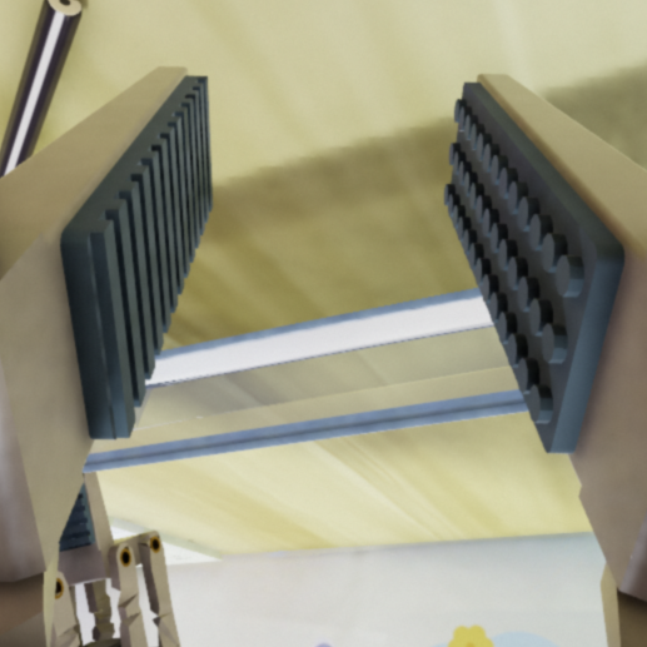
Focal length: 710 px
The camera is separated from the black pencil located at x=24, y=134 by 163 millimetres.
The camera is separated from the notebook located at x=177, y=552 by 595 millimetres.
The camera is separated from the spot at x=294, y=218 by 206 millimetres.
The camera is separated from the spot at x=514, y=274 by 67 millimetres.
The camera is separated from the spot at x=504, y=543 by 551 millimetres.
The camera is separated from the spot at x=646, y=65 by 158 millimetres.
